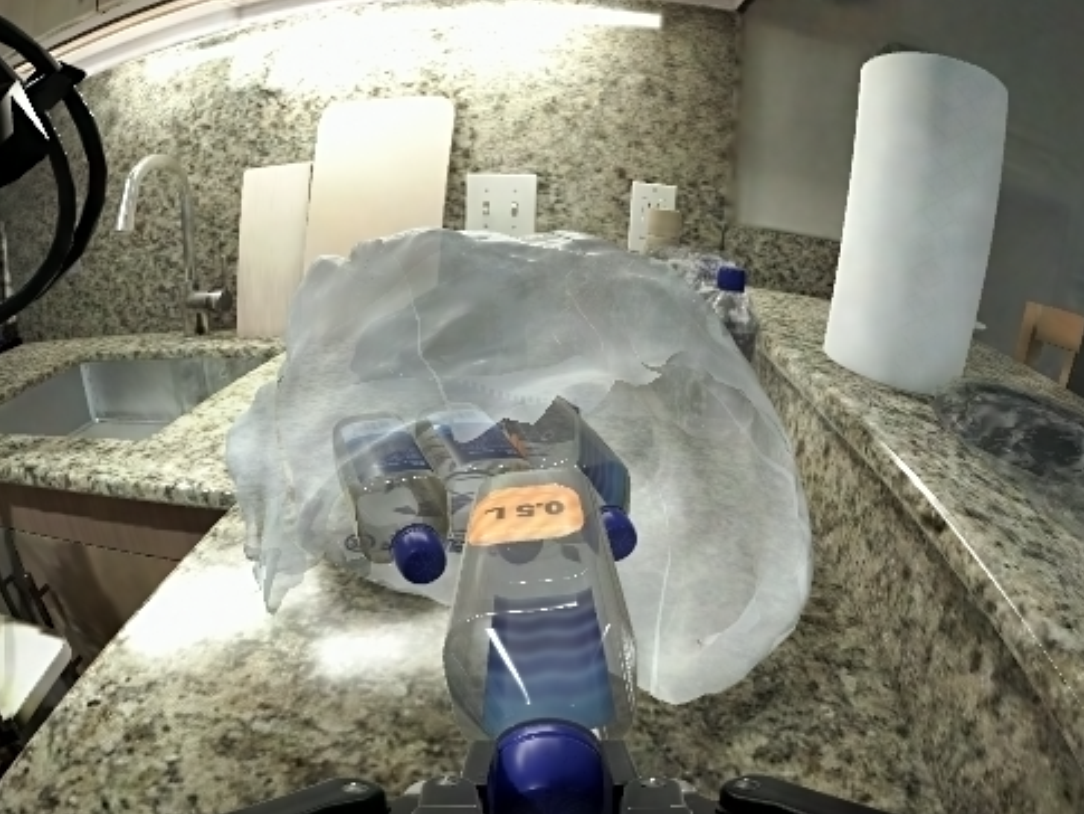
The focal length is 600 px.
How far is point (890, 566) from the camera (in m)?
0.319
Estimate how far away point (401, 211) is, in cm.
86.2
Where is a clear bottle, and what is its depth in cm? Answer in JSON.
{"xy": [544, 633], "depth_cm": 16.9}
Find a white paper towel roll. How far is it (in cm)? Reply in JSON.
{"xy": [908, 287], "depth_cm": 39.5}
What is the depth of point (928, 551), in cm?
27.8
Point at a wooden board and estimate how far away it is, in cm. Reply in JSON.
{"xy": [271, 249], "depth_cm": 91.1}
